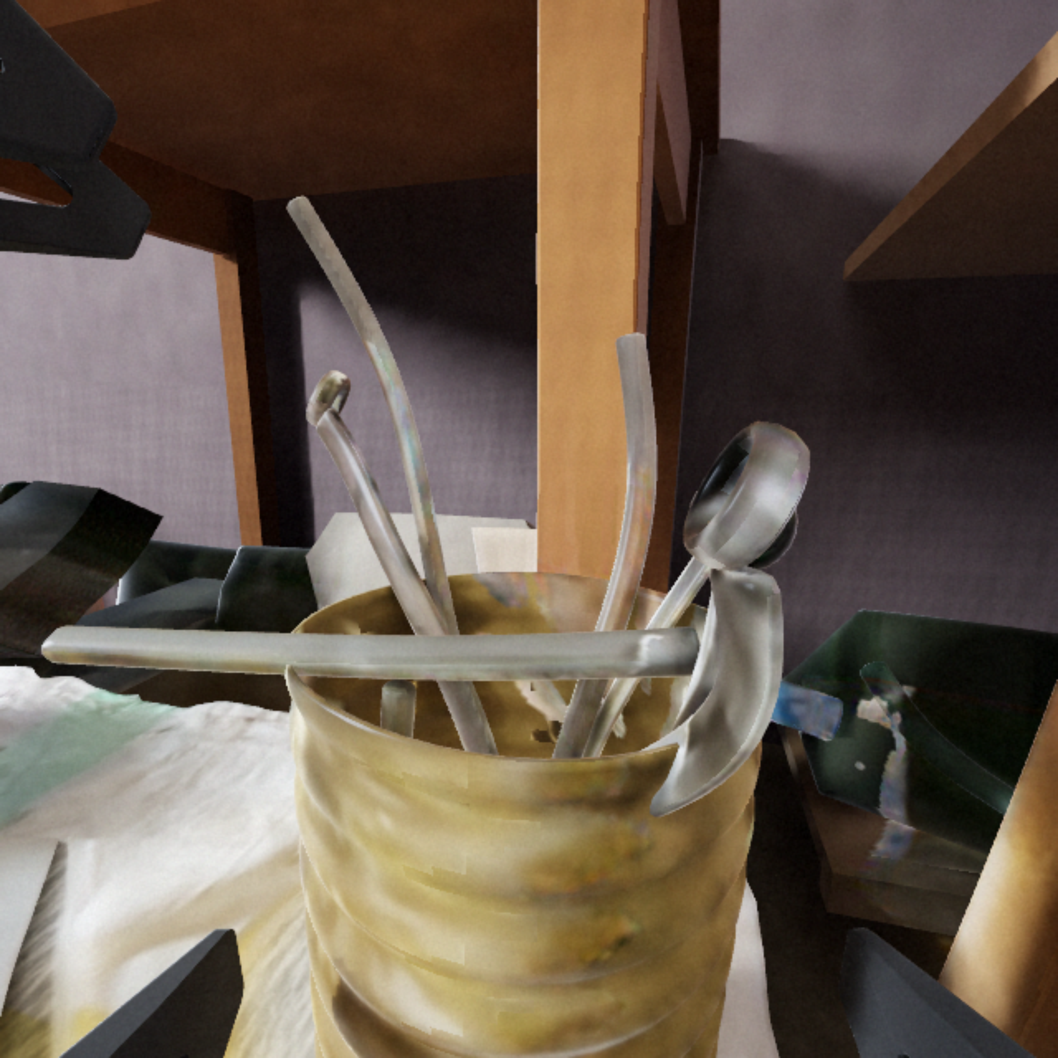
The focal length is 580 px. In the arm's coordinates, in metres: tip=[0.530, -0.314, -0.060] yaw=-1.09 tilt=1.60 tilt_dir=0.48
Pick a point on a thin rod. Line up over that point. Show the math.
Thin rod: pixel (303, 214)
Going straight down, the gripper lands at: (539, 1039)
Gap right in the image ≈ -0.058 m
Gap up in the image ≈ 0.074 m
Image right, in the arm's axes = (cos(yaw), sin(yaw)) = (cos(-1.09), sin(-1.09)) = (0.462, -0.887)
Image up, in the arm's axes = (-sin(yaw), cos(yaw)) = (0.887, 0.462)
Move = gap right × image right + gap up × image up = -0.058 × (0.462, -0.887) + 0.074 × (0.887, 0.462) = (0.039, 0.086) m
Goal = tip + move = (0.530, -0.314) + (0.039, 0.086) = (0.569, -0.228) m
Distance to move = √(0.039² + 0.086²) = 0.094 m
Already lined up (within 0.02 m)? 0.094 ≥ 0.02, so no
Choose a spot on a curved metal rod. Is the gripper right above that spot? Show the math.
Curved metal rod: pixel (635, 531)
Going straight down, the gripper lands at: (539, 1039)
Gap right in the image ≈ 0.024 m
Gap up in the image ≈ 0.068 m
Image right, in the arm's axes = (cos(yaw), sin(yaw)) = (cos(-1.09), sin(-1.09)) = (0.462, -0.887)
Image up, in the arm's axes = (-sin(yaw), cos(yaw)) = (0.887, 0.462)
Move = gap right × image right + gap up × image up = 0.024 × (0.462, -0.887) + 0.068 × (0.887, 0.462) = (0.071, 0.010) m
Goal = tip + move = (0.530, -0.314) + (0.071, 0.010) = (0.601, -0.304) m
Distance to move = √(0.071² + 0.010²) = 0.072 m
Lined up (within 0.02 m)? 0.072 ≥ 0.02, so no
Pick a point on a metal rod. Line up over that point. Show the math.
Metal rod: pixel (328, 417)
Going straight down, the gripper lands at: (539, 1039)
Gap right in the image ≈ -0.060 m
Gap up in the image ≈ 0.088 m
Image right, in the arm's axes = (cos(yaw), sin(yaw)) = (cos(-1.09), sin(-1.09)) = (0.462, -0.887)
Image up, in the arm's axes = (-sin(yaw), cos(yaw)) = (0.887, 0.462)
Move = gap right × image right + gap up × image up = -0.060 × (0.462, -0.887) + 0.088 × (0.887, 0.462) = (0.050, 0.094) m
Goal = tip + move = (0.530, -0.314) + (0.050, 0.094) = (0.580, -0.220) m
Distance to move = √(0.050² + 0.094²) = 0.106 m
Already lined up (within 0.02 m)? 0.106 ≥ 0.02, so no
